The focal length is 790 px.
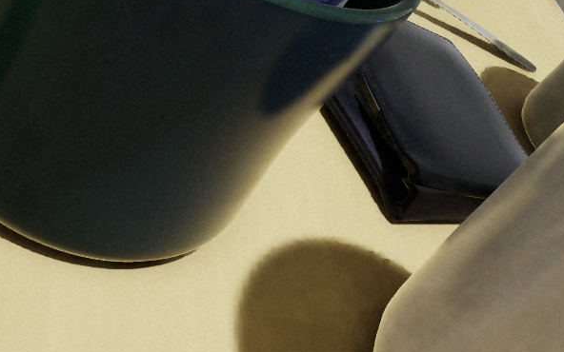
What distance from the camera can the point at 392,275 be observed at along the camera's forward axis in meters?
0.255

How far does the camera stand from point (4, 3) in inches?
6.01

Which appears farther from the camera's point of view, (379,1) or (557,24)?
(557,24)

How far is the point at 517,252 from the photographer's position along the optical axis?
0.569ft

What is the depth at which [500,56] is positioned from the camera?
0.435m

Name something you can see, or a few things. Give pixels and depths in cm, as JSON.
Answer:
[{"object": "dark mug", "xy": [15, 48], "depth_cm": 15.6}, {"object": "spoon", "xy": [531, 68], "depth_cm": 44.1}]

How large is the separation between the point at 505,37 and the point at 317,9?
1.115 feet

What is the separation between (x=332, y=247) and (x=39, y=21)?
0.128 meters

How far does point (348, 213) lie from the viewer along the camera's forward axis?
0.264 metres

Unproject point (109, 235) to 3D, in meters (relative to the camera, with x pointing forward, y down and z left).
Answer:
(0.184, 0.014, 0.041)

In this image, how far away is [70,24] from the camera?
147 millimetres

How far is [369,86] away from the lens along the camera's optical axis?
29.3cm

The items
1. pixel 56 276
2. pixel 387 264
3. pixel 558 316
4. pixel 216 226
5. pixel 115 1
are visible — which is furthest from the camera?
pixel 387 264

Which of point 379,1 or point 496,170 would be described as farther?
point 496,170

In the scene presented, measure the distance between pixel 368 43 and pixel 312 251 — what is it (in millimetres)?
93

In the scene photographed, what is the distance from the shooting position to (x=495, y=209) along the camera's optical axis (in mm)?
188

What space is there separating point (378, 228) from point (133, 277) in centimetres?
10.0

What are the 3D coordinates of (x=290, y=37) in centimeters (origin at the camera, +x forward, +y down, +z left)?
(14.8, -2.6, -0.1)
